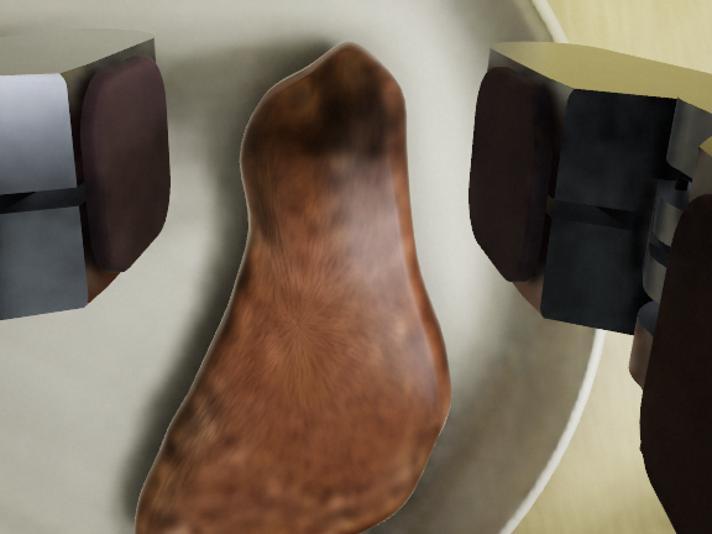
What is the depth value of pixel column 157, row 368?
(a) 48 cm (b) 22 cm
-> (b)
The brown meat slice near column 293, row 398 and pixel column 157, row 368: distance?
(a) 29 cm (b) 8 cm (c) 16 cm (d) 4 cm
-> (d)
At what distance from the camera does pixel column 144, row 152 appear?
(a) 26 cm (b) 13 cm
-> (b)
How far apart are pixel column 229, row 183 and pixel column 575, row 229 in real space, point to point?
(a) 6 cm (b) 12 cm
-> (b)
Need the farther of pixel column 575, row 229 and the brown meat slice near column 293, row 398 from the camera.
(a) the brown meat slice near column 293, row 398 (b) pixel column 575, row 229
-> (a)
